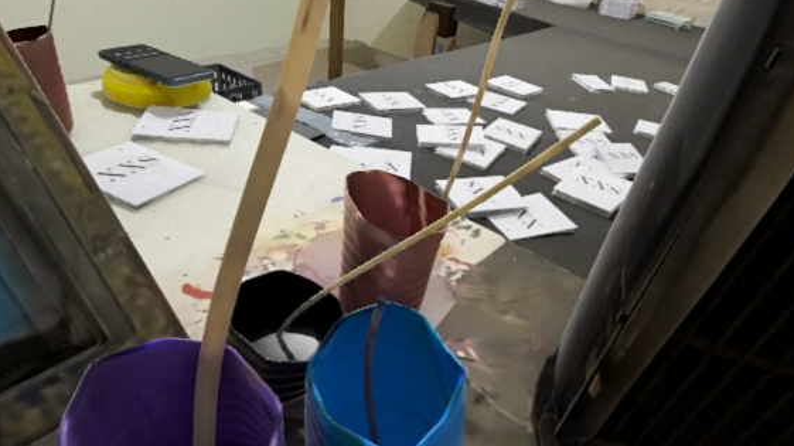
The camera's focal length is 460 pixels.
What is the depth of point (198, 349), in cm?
18.8
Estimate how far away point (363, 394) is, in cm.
27.2
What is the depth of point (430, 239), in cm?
31.0
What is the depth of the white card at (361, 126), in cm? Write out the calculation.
Real size ≈ 10.8 cm
Edge pixels: (332, 122), (391, 131)
Size in pixels = √((391 − 332)² + (131 − 122)²) = 60 px
Depth = focal length × real size ÷ size in pixels = 460 × 10.8 ÷ 60 = 82.8 cm
